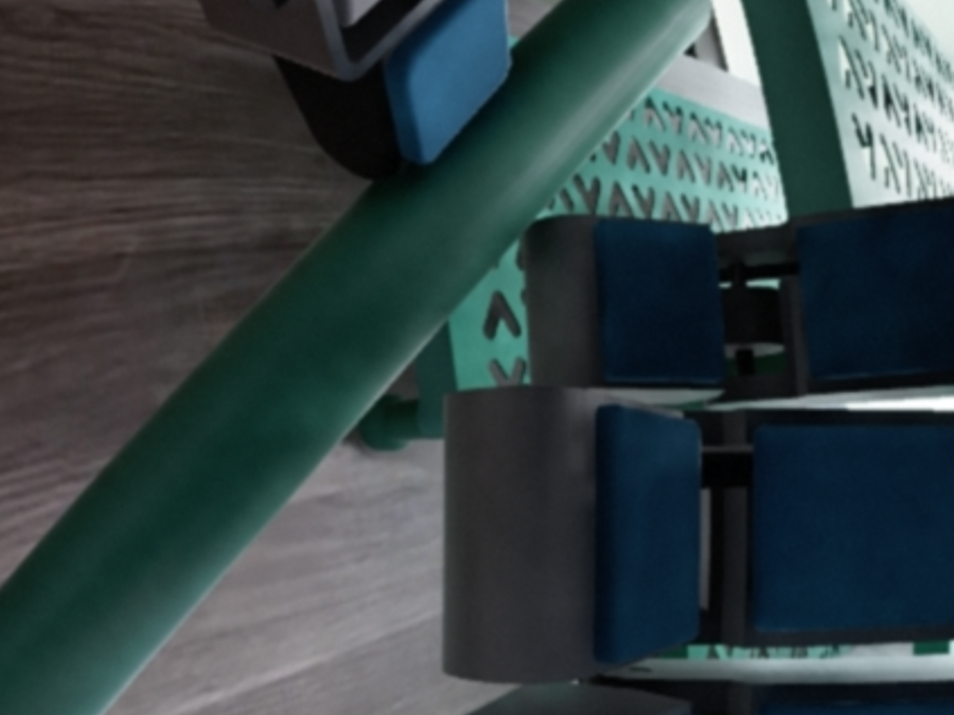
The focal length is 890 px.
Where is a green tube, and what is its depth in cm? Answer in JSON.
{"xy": [285, 357], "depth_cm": 10.3}
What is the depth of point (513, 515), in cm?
7.0
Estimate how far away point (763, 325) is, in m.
0.122
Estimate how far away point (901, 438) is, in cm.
8.4
